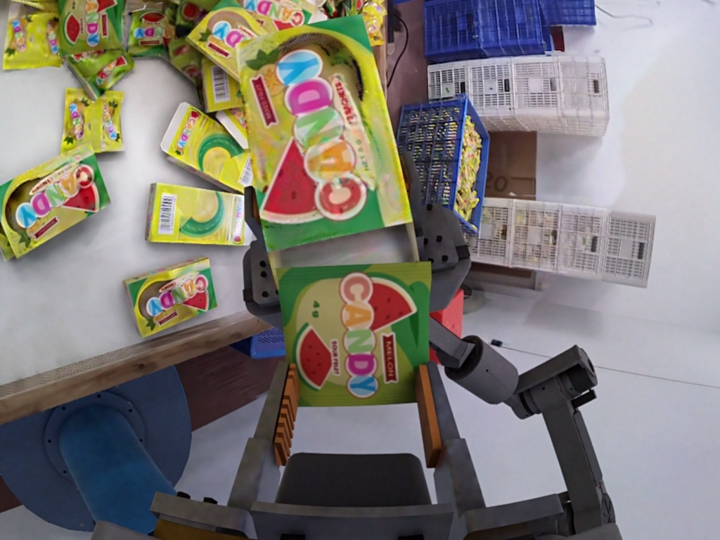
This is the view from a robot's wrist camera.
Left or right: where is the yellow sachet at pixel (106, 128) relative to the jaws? left
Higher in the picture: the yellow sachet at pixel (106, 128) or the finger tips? the yellow sachet at pixel (106, 128)
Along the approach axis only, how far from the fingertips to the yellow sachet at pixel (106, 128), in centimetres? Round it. about 17 centimetres
